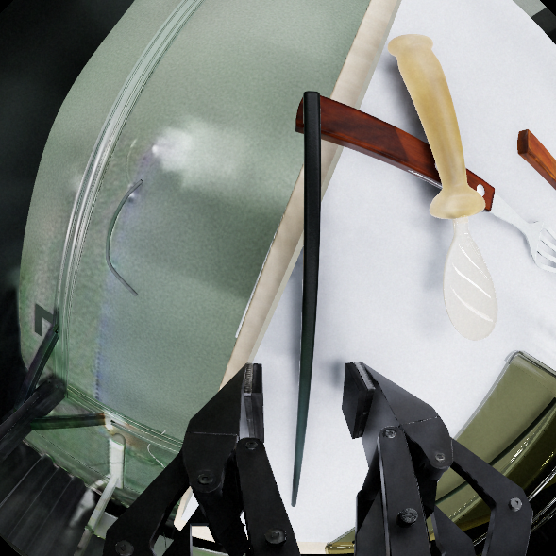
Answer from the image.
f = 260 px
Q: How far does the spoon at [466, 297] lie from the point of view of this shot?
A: 9.0 centimeters
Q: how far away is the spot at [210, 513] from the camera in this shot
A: 3.9 centimeters
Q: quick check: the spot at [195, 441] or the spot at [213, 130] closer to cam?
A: the spot at [195, 441]
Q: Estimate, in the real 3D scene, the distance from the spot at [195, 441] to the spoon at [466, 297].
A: 11.0 centimeters
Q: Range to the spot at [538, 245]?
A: 10.0 centimeters
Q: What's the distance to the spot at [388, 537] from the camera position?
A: 2.8 centimeters
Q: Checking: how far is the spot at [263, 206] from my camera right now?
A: 69.7 centimeters
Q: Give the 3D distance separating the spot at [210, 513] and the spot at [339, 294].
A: 8.9 centimeters
